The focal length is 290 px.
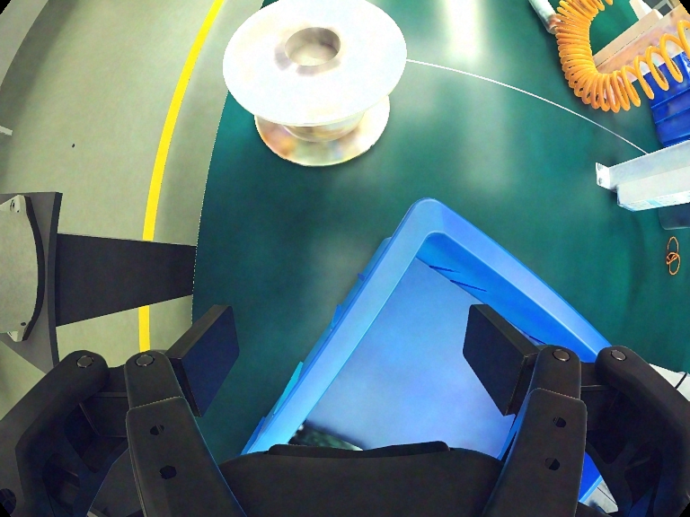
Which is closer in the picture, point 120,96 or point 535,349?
point 535,349

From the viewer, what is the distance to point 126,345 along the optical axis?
103.4cm

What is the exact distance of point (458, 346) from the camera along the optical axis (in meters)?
0.310

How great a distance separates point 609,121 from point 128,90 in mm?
1848

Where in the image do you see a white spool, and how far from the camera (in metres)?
(286, 64), 0.204 metres

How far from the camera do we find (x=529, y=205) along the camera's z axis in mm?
319

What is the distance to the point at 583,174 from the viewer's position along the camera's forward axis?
1.049 ft

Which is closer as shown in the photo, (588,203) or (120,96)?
(588,203)

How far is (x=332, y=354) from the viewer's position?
0.148m

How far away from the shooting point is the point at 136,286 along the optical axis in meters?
0.455

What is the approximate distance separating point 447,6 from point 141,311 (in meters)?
1.414

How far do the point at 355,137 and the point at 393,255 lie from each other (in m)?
0.212

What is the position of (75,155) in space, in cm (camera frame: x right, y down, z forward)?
(-146.6, -56.1, 103.2)

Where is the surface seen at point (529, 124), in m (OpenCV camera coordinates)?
(0.257, -0.187, 0.319)

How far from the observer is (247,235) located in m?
0.318

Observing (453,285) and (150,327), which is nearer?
(453,285)

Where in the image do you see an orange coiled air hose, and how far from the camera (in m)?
(582, 51), 0.260 m

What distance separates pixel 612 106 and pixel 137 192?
151.9 cm

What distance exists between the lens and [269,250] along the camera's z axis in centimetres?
31.8
